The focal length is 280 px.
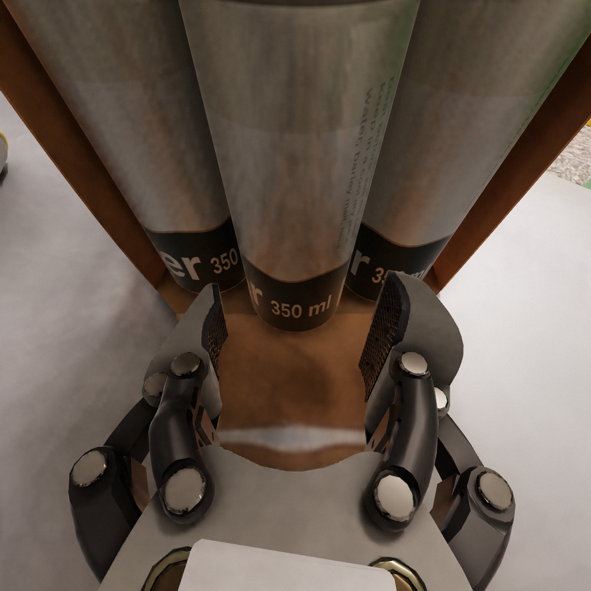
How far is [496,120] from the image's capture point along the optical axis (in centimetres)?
8.5

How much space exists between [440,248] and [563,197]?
20.3 cm

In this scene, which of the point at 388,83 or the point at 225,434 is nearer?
the point at 388,83

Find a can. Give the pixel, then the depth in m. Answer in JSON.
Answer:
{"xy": [257, 76], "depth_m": 0.059}

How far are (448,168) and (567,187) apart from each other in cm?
25.1

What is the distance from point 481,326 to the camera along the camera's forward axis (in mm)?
180

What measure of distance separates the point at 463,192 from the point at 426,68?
0.046 meters

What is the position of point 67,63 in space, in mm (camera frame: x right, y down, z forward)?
(-64, -65, 79)

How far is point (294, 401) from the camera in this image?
14.5cm

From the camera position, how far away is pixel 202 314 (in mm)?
106

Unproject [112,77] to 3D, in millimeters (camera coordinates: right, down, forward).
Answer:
(-53, -63, 81)

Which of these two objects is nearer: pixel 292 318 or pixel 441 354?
pixel 441 354

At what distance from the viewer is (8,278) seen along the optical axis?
0.658 feet

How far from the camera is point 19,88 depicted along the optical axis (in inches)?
3.68

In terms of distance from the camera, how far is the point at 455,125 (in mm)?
87

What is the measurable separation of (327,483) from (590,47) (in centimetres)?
16.2

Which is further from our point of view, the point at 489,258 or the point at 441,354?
the point at 489,258

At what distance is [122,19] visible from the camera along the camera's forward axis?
0.072 meters
